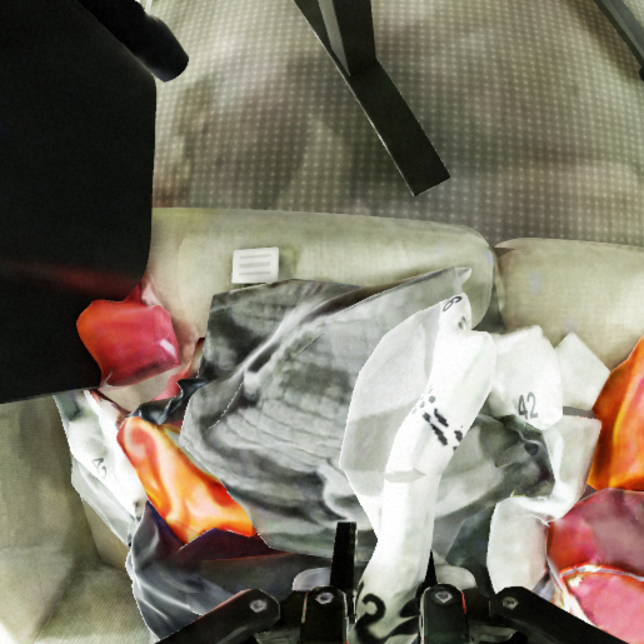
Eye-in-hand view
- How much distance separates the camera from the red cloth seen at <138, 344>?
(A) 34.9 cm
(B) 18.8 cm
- (A)
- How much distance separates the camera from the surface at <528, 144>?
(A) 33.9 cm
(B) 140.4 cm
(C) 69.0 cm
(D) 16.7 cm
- (C)
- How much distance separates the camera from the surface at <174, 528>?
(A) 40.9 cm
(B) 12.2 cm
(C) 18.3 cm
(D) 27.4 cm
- (D)
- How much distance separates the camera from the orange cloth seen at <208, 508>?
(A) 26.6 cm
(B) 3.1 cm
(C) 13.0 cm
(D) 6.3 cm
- (A)
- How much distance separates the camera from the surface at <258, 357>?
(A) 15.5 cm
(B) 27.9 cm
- (B)
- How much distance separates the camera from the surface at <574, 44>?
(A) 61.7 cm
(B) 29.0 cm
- (A)
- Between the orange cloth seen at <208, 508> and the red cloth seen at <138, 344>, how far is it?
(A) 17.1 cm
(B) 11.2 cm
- (A)
